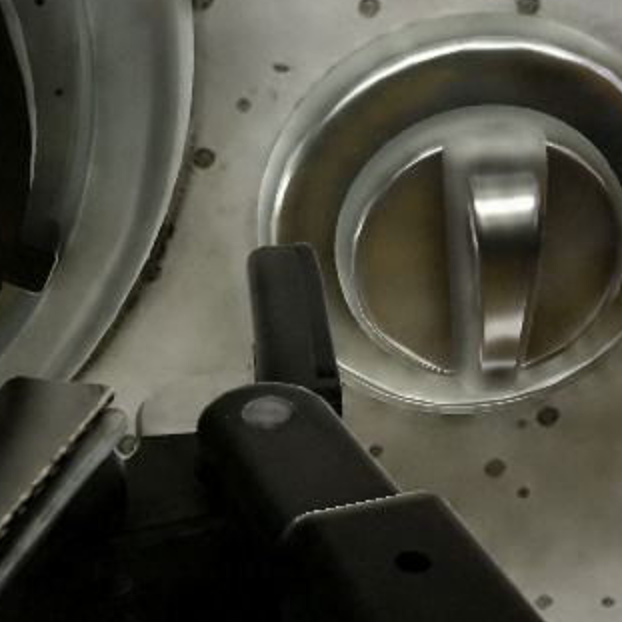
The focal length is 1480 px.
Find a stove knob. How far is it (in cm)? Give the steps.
Location: (517, 271)
Edge pixels: (379, 345), (586, 138)
Size in the image = √((586 - 379)² + (345 - 138)²) = 293 px
Physical size ≈ 3.5 cm
Distance = focal length · physical size / size in the image = 1480 · 3.5 / 293 = 17.7 cm
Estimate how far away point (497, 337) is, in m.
0.170
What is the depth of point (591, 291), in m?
0.178
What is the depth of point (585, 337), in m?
0.188
